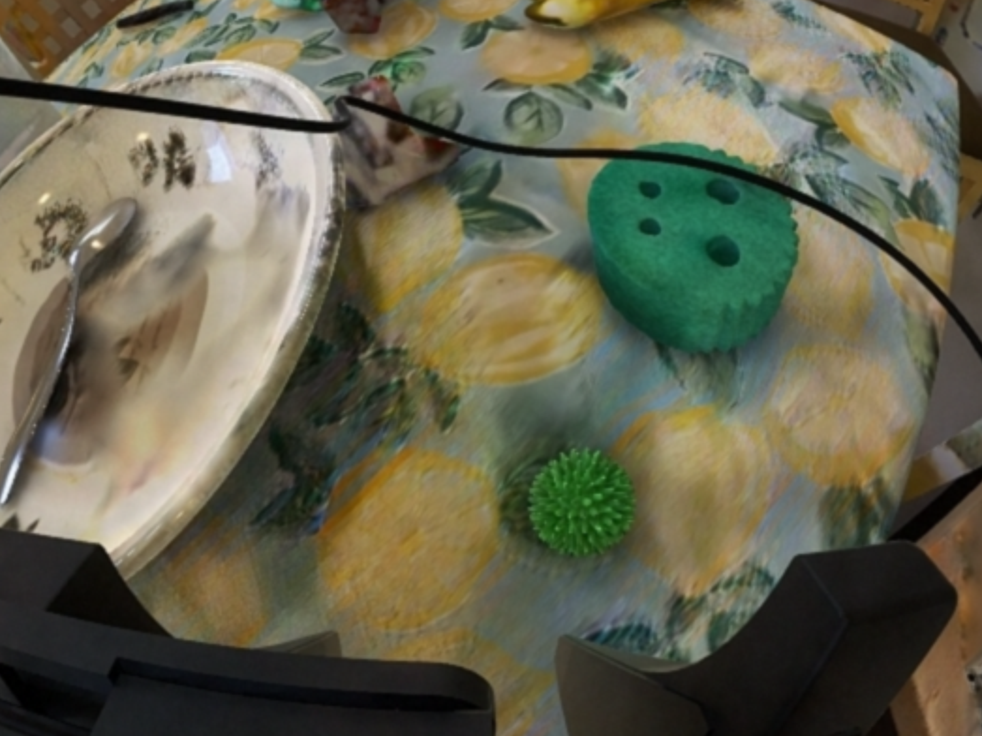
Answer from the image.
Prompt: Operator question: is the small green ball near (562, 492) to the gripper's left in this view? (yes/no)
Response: No.

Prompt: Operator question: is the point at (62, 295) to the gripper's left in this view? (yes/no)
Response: Yes.

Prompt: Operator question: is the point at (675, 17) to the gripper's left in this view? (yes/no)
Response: No.

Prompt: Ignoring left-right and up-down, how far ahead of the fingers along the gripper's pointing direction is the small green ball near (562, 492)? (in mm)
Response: ~50 millimeters.

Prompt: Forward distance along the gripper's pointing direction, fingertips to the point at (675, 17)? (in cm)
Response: ~31.7 centimeters.

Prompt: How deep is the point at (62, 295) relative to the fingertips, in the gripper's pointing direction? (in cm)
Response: ~19.2 centimeters.

